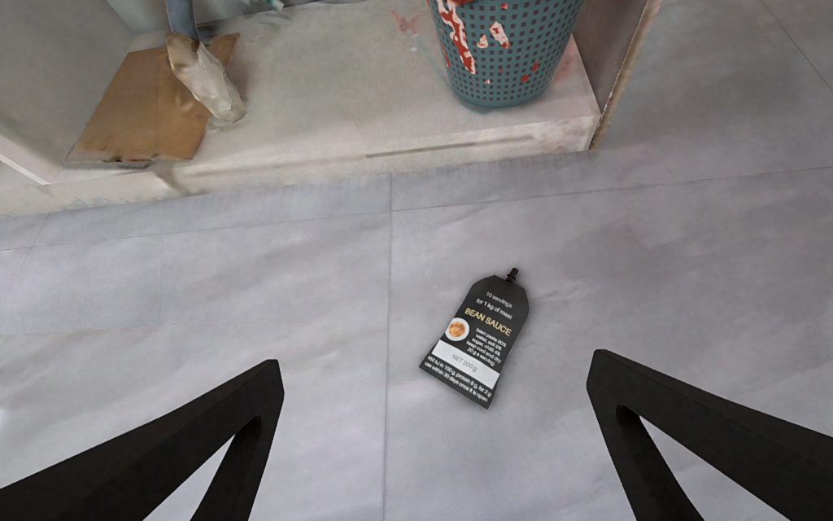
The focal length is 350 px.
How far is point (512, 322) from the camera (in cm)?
52.4
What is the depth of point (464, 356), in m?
0.507
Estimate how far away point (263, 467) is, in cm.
9.0
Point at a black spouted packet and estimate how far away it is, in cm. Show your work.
Position in the image: (490, 304)
Edges: (453, 388), (517, 284)
Apparent size = √((517 − 453)² + (388 − 284)²) = 122 px
True size ≈ 18.5 cm
Depth = focal length × true size / apparent size = 350 × 18.5 / 122 = 53.1 cm
